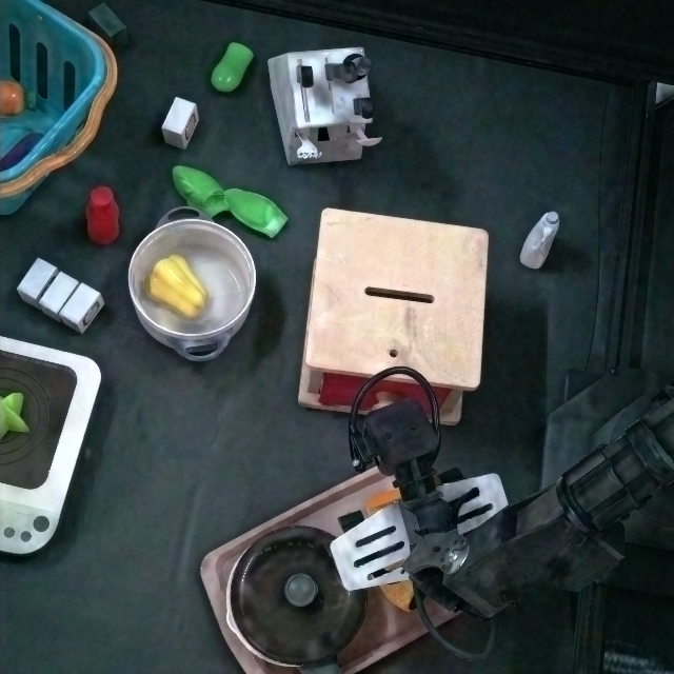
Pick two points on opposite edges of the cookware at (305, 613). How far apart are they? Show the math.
Actual size: about 11.5 cm
Endpoints: (260, 538), (332, 657)
Size in the image = sqrt((332 - 260)^2 + (657 - 538)^2) = 139 px
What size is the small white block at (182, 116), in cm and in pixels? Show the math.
Actual size: about 4.6 cm
Endpoints: (170, 144), (189, 102)
Size in the image = sqrt((189 - 170)^2 + (144 - 102)^2) = 46 px
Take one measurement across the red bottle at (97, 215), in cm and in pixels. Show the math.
Actual size: about 2.8 cm
Endpoints: (86, 215), (117, 215)
Size in the image = 117 - 86 = 31 px
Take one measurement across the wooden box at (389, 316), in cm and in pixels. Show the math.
Actual size: about 15.1 cm
Endpoints: (308, 306), (483, 328)
Size in the image = sqrt((483 - 308)^2 + (328 - 306)^2) = 176 px
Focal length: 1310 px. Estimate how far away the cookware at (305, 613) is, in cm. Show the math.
Distance = focal length * actual size / size in the image = 1310 * 11.5 / 139 = 108.4 cm
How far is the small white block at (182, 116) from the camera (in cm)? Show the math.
Distance = focal length * actual size / size in the image = 1310 * 4.6 / 46 = 131.0 cm
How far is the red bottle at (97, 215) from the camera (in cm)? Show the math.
Distance = focal length * actual size / size in the image = 1310 * 2.8 / 31 = 118.3 cm
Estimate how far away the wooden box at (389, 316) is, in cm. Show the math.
Distance = focal length * actual size / size in the image = 1310 * 15.1 / 176 = 112.4 cm
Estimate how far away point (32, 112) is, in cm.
128.2
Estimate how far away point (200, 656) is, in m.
1.12
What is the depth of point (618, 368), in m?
1.22
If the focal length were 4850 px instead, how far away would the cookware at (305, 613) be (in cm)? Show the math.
Distance = focal length * actual size / size in the image = 4850 * 11.5 / 139 = 401.3 cm
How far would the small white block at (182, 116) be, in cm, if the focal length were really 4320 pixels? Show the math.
Distance = focal length * actual size / size in the image = 4320 * 4.6 / 46 = 432.0 cm
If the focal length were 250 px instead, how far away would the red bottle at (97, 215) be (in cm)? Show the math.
Distance = focal length * actual size / size in the image = 250 * 2.8 / 31 = 22.6 cm
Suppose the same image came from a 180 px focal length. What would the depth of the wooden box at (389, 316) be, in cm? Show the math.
Distance = focal length * actual size / size in the image = 180 * 15.1 / 176 = 15.4 cm
